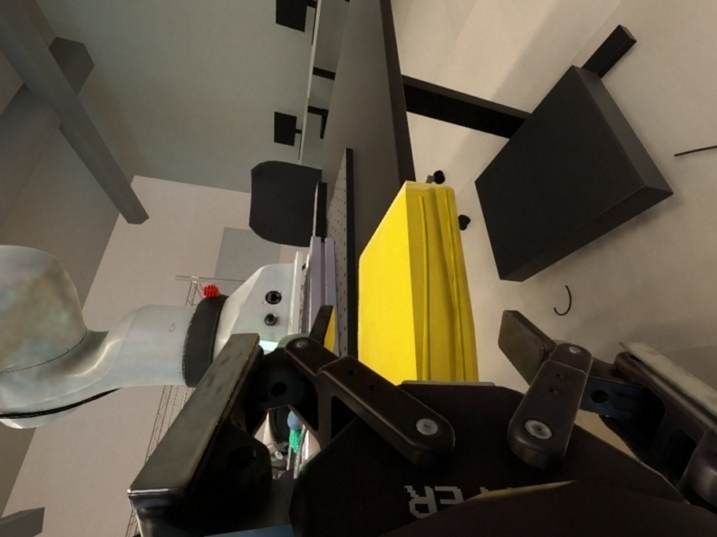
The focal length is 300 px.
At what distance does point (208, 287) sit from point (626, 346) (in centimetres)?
46.3

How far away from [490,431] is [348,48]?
0.85 meters

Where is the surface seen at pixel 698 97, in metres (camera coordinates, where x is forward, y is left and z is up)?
(0.616, -0.732, 0.367)

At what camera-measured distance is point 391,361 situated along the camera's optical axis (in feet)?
0.74

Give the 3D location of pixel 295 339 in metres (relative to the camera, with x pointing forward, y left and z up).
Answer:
(0.112, 0.023, -0.027)

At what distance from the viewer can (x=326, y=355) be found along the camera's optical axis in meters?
0.10

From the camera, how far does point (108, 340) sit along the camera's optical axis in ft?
1.28

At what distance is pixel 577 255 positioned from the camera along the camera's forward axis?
847mm

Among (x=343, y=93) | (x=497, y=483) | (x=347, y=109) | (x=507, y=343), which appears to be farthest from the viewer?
(x=343, y=93)

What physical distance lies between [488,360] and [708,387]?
4.004 feet

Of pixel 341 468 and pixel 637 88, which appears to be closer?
pixel 341 468

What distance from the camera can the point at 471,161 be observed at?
1430 millimetres

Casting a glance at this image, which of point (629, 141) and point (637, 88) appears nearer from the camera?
point (629, 141)

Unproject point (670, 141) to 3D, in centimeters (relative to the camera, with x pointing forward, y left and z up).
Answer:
(65.7, -71.5, 29.0)

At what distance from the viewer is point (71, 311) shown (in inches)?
15.61

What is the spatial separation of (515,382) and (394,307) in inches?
40.27

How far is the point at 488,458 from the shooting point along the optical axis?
66 mm

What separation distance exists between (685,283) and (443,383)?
0.84 metres

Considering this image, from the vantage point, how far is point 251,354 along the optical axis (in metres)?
0.10

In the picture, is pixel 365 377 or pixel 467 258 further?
pixel 467 258

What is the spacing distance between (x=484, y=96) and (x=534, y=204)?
0.83 meters

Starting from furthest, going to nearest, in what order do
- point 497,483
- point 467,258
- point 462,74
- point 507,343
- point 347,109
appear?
1. point 462,74
2. point 467,258
3. point 347,109
4. point 507,343
5. point 497,483

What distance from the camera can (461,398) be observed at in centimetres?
8.6
